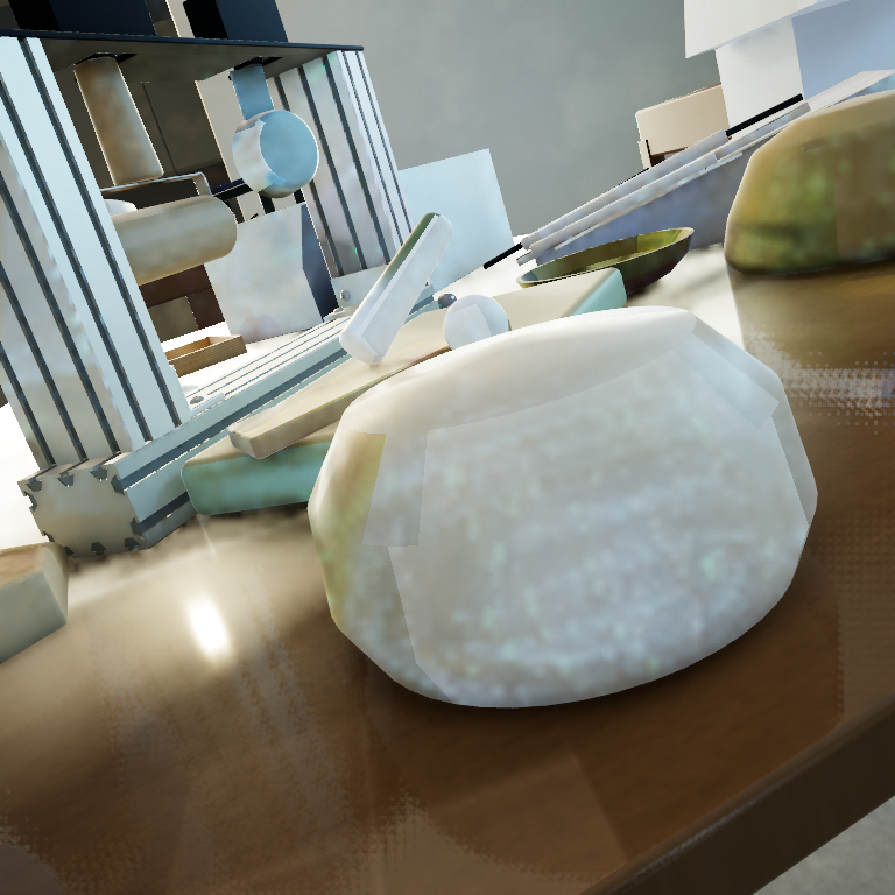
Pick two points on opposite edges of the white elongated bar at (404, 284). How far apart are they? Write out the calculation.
True span ≈ 10.4 cm
Edges: (354, 356), (449, 221)
Apparent span = √((449 − 354)² + (356 − 221)²) = 165 px
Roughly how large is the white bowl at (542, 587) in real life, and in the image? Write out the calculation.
True span ≈ 13.9 cm
Edges: (321, 572), (805, 451)
Apparent span = √((805 − 321)² + (572 − 451)²) = 499 px
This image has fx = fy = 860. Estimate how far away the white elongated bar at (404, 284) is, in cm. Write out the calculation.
Distance from the camera = focal length × true span ÷ apparent span = 860 × 10.4 ÷ 165 = 54.2 cm
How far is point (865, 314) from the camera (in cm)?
48.3
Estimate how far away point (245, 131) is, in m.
0.68
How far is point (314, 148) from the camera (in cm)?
70.6
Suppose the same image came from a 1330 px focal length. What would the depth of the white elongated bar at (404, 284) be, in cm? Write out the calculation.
Distance from the camera = focal length × true span ÷ apparent span = 1330 × 10.4 ÷ 165 = 83.8 cm
